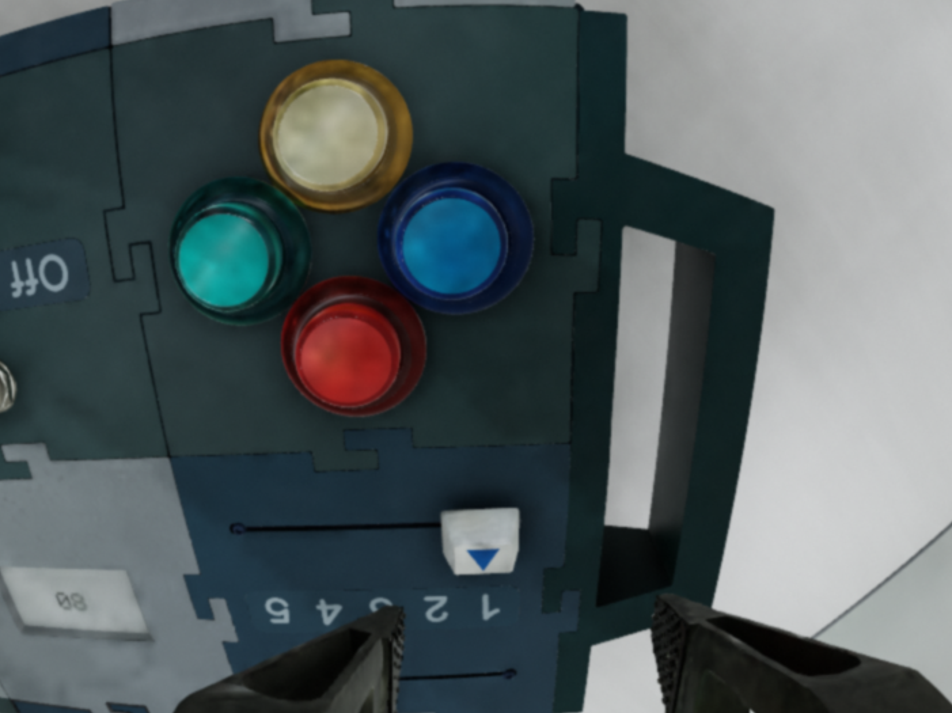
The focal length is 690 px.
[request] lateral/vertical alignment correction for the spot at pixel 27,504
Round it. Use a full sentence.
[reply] Lining up the fingers on the spot at pixel 27,504 means moving them 14 cm to the left and 1 cm up.
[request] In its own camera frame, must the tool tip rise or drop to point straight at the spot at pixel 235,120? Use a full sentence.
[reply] Aiming the end effector at the spot at pixel 235,120 requires, in the camera image, a move up.
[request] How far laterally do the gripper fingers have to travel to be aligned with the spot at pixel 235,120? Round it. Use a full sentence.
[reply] The arm's lateral step to align the jaws with the spot at pixel 235,120 is 6 cm to the left.
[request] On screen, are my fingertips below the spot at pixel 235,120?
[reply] Yes.
